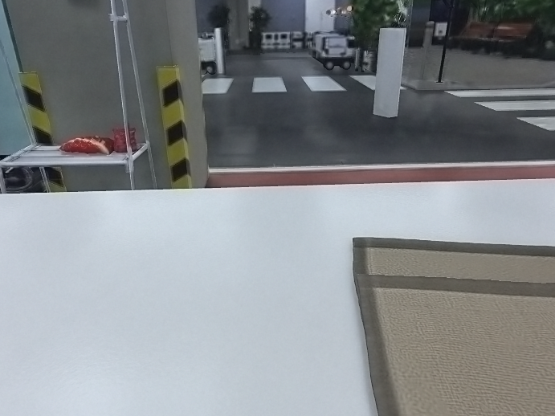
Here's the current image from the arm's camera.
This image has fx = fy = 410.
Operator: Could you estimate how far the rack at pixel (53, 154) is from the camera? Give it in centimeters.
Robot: Looks like 178.0cm.
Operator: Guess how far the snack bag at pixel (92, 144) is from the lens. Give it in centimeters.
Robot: Close to 175.6cm.
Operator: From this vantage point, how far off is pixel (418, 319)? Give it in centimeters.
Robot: Its depth is about 26.0cm.
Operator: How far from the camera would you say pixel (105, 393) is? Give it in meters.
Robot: About 0.215m from the camera.
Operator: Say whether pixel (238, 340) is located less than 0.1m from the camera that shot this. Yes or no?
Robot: No
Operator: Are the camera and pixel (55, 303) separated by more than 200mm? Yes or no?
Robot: Yes
